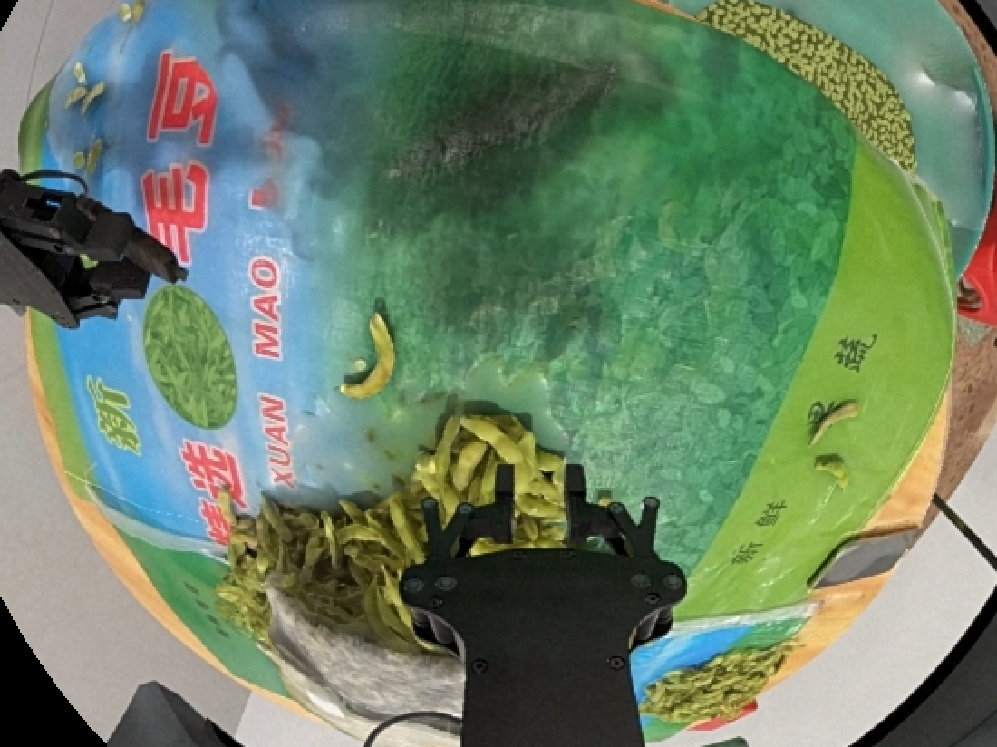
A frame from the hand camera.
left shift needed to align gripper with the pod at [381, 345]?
Yep
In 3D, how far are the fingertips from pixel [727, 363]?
130 millimeters
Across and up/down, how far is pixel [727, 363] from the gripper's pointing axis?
Right: 111 millimeters and up: 23 millimeters
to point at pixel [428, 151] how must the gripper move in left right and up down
Left: 51 millimeters and up: 140 millimeters
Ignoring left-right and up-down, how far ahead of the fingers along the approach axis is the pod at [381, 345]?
61 millimeters
